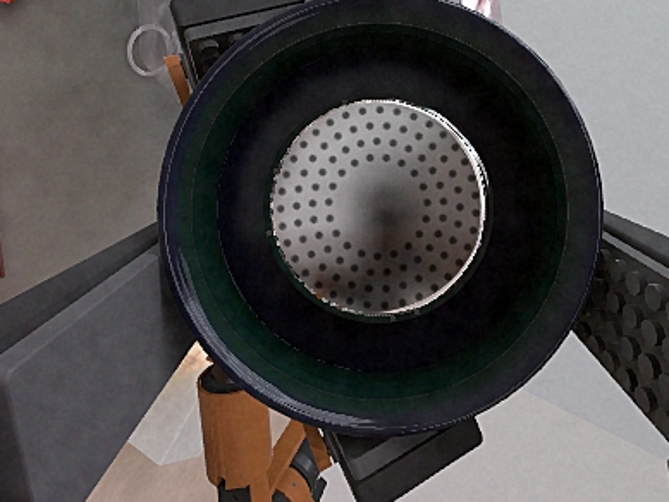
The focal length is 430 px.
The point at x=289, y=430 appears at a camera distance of 56.4 cm.
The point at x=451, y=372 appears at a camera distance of 7.7 cm.
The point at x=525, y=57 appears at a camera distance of 5.9 cm.
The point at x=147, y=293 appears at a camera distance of 6.6 cm.
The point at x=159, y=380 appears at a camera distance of 7.1 cm.
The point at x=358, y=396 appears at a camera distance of 7.5 cm.
